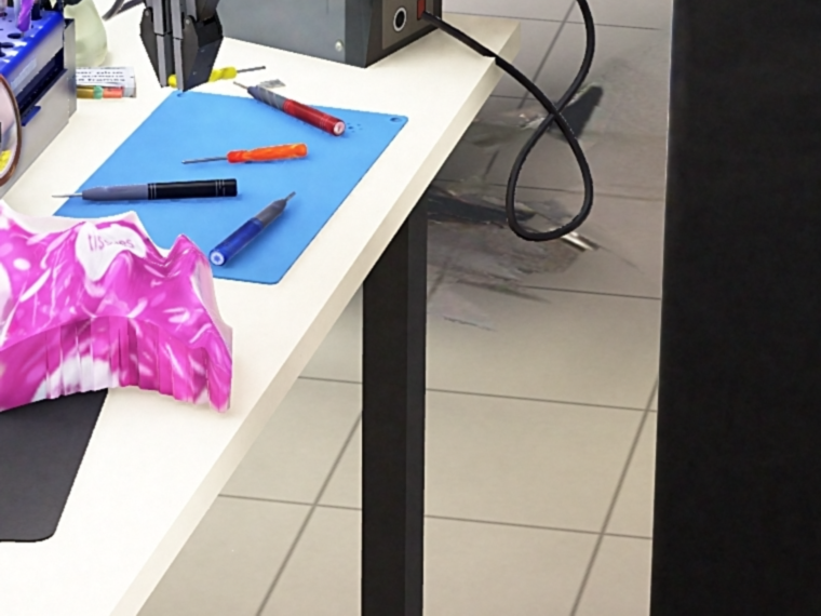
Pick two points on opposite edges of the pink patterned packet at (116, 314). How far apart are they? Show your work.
Real size ≈ 11.6 cm
Edge pixels: (116, 215), (116, 386)
Apparent size = 386 − 215 = 171 px
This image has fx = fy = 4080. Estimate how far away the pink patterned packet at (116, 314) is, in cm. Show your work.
Distance = focal length × real size / apparent size = 4080 × 11.6 / 171 = 276.8 cm
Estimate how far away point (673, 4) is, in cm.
271.1
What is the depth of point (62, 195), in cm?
291.8
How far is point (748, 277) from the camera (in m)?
2.763
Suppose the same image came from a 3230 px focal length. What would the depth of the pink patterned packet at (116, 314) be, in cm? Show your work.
Distance = focal length × real size / apparent size = 3230 × 11.6 / 171 = 219.1 cm
